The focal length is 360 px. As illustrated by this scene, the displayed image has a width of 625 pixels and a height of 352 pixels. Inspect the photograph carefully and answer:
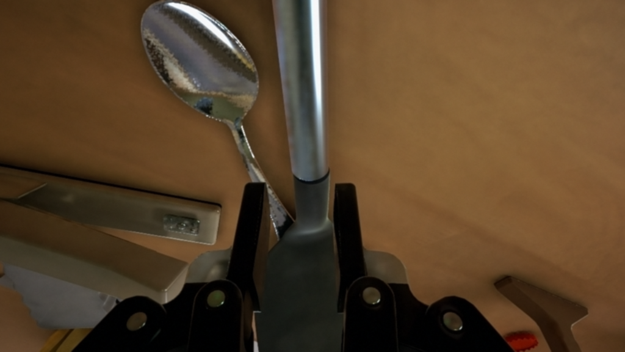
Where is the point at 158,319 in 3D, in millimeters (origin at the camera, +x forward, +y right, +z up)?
(84, -36, -34)

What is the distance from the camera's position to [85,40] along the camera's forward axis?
0.15 metres

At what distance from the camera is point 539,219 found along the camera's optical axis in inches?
9.13

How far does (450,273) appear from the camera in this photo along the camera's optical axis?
27.6cm

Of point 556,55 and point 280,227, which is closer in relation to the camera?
point 556,55

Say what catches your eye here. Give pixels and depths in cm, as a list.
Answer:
- brown game board [556,330]: 26.7 cm
- silver spoon [202,57]: 15.3 cm
- stapler [71,249]: 18.1 cm

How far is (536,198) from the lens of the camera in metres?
0.22

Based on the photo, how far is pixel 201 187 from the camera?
0.21 m

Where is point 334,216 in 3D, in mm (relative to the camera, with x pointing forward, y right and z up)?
(111, 7, -12)

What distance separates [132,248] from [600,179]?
265mm

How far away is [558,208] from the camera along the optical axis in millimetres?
224

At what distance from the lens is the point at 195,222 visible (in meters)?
0.22

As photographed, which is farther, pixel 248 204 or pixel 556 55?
pixel 556 55

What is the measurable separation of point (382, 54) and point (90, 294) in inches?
10.16

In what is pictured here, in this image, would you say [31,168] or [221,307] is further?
[31,168]

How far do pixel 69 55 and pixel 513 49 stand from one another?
0.638ft

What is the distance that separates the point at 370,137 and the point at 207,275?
0.12 metres

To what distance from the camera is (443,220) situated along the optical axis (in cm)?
23.4
